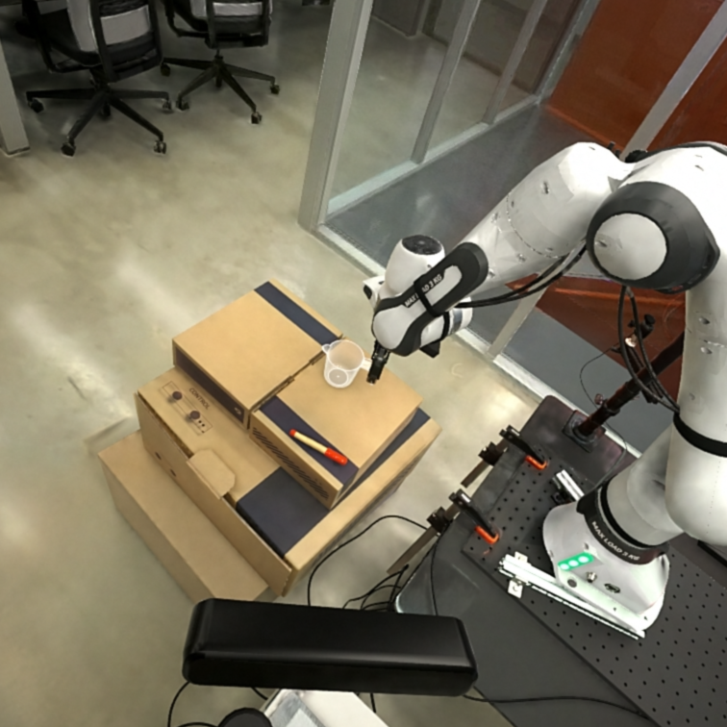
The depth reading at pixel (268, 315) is 49 in.
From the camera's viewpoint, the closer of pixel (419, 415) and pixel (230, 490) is pixel (230, 490).
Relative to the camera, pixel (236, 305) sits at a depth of 49 in.
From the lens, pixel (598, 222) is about 20 in away.
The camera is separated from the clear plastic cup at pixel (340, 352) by 46 in.
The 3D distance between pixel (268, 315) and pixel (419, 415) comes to 18 in.
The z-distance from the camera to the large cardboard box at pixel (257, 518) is 42 in.
